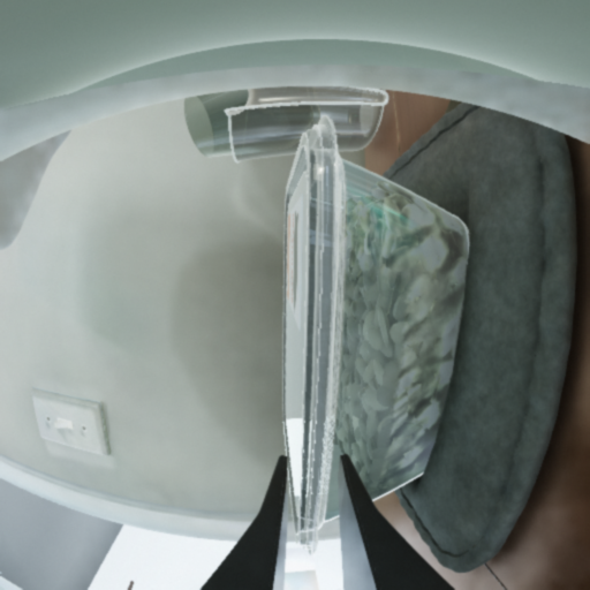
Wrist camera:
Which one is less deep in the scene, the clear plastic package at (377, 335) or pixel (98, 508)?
clear plastic package at (377, 335)
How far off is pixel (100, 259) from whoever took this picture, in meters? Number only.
0.281
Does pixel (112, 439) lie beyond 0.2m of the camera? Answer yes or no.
Yes
